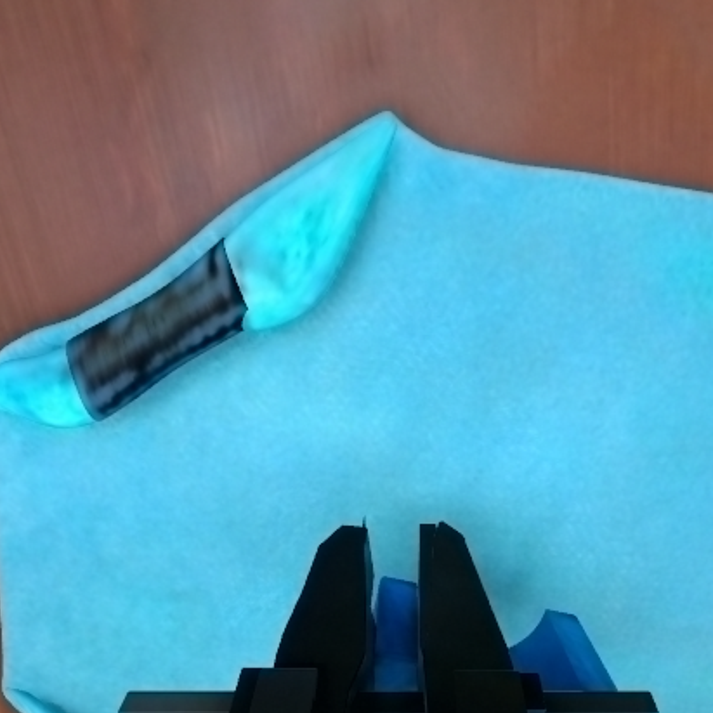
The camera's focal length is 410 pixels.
(1) depth of the spot at pixel (443, 564)
Answer in inches.
Solution: I'd say 3.4 inches.
(2) Measure how far the spot at pixel (661, 706) and the spot at pixel (443, 564) are from each other. Answer in inches.
Solution: About 5.0 inches, straight-line.
(3) depth of the spot at pixel (661, 706)
Answer in inches.
Solution: Maybe 4.8 inches.
(4) What's the range from the camera to the spot at pixel (215, 533) in inches?
Solution: About 5.2 inches from the camera.
(5) The spot at pixel (68, 354) — depth in inches?
Solution: 4.8 inches.
(6) Tell me the distance from the viewpoint to the spot at pixel (493, 96). Answer in inches.
Solution: 4.4 inches or so.
